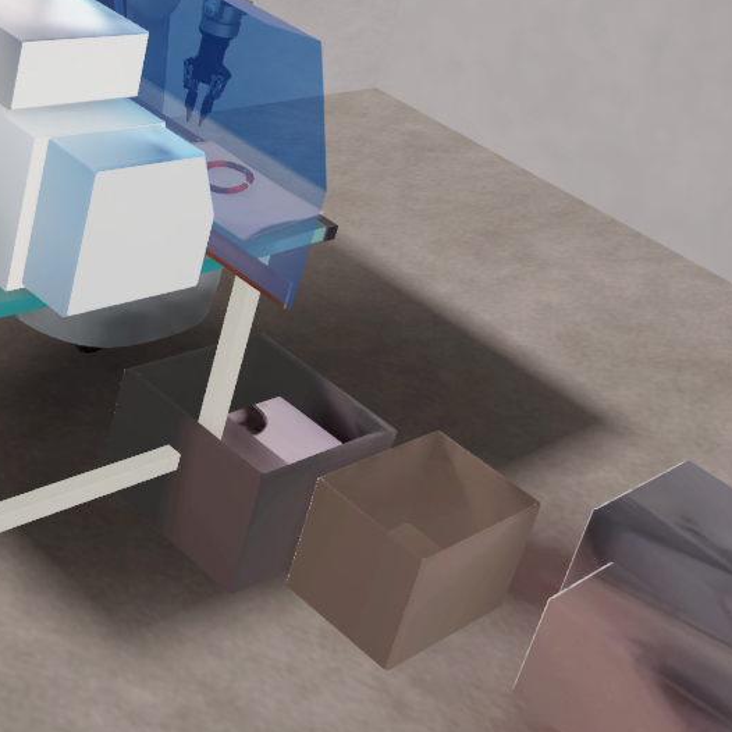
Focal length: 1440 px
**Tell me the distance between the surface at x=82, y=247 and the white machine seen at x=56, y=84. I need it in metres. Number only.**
0.26

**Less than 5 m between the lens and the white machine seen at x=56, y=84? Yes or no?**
yes

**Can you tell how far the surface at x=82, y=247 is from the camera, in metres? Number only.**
2.05

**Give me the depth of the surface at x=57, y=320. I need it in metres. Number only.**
3.30

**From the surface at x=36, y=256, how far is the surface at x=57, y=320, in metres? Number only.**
1.22

